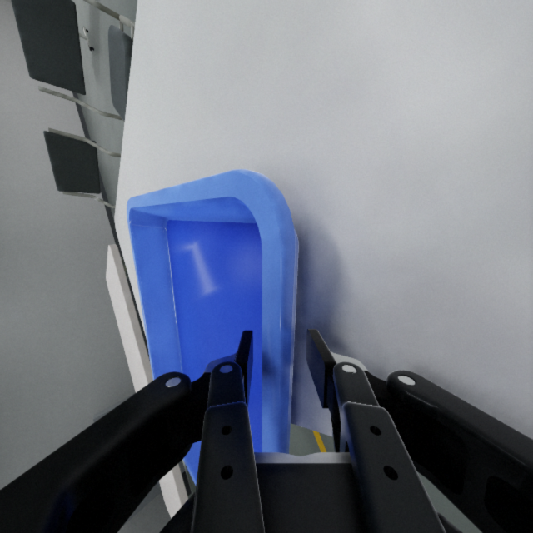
forward reach from the gripper tips to the surface at column 196, row 281: 127 millimetres
jaw tips to the surface at column 250, row 248 forward along the gripper's pointing direction: 47 millimetres
gripper lateral delta to the surface at column 196, row 281: left by 96 millimetres
measured depth of the surface at column 206, row 217: 200 millimetres
the surface at column 250, row 248 horizontal side vs hand: left
